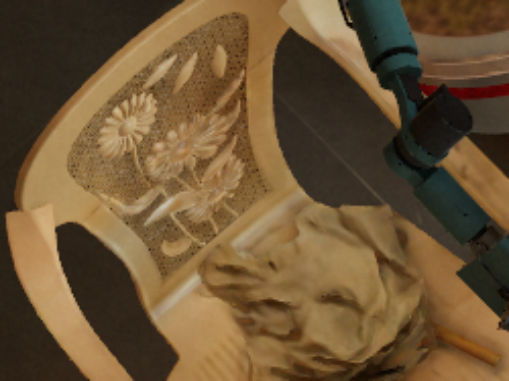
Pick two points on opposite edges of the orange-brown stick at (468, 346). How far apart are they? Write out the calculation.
Physical span ~ 9.3 cm
Edge pixels: (432, 328), (499, 362)
Span in pixels = sqrt((499 - 432)**2 + (362 - 328)**2) = 75 px
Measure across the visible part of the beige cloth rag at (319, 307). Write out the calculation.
Physical span ~ 21.9 cm
Edge pixels: (246, 340), (412, 267)
Span in pixels = sqrt((412 - 246)**2 + (340 - 267)**2) = 181 px
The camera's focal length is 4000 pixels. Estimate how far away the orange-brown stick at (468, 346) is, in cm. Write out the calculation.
Distance from the camera = focal length * physical span / span in pixels = 4000 * 9.3 / 75 = 496.0 cm
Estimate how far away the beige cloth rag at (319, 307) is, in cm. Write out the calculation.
Distance from the camera = focal length * physical span / span in pixels = 4000 * 21.9 / 181 = 484.0 cm
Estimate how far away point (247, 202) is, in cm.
483.9
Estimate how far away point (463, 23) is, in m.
5.009
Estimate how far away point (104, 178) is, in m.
4.584
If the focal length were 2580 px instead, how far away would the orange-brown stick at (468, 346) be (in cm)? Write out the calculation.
Distance from the camera = focal length * physical span / span in pixels = 2580 * 9.3 / 75 = 319.9 cm
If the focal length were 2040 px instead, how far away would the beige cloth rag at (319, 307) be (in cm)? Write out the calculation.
Distance from the camera = focal length * physical span / span in pixels = 2040 * 21.9 / 181 = 246.8 cm
